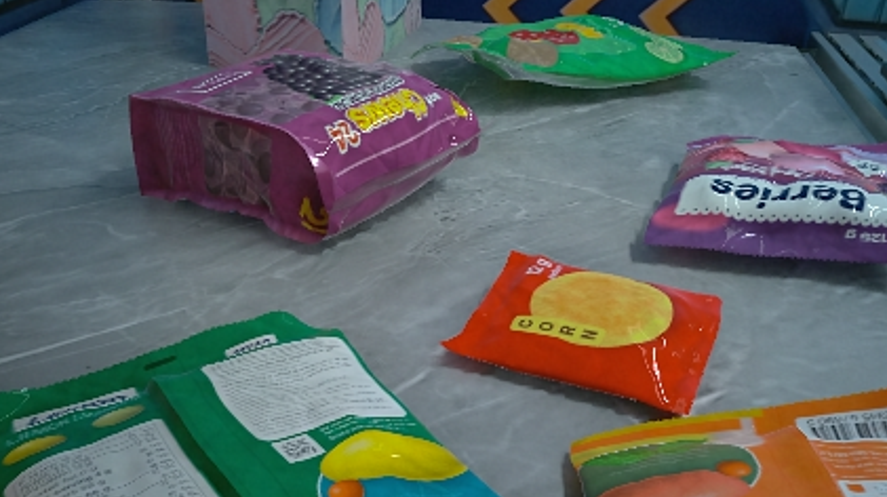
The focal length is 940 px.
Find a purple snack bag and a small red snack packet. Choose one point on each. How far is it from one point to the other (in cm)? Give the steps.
Purple snack bag: at (270, 116), depth ≈ 46.2 cm
Small red snack packet: at (620, 335), depth ≈ 37.8 cm
Difference in the image plane ≈ 19.4 cm
Depth difference = 46.2 − 37.8 = 8.4 cm
Total distance = √(difference in the image plane² + depth difference²) = √(19.4² + 8.4²) = 21.1 cm
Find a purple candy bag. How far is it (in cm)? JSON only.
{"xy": [845, 215], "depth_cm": 45.6}
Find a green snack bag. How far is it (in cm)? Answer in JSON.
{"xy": [258, 449], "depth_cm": 28.4}
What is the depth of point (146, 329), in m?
0.400
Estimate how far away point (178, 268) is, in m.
0.449
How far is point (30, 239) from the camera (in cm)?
46.8
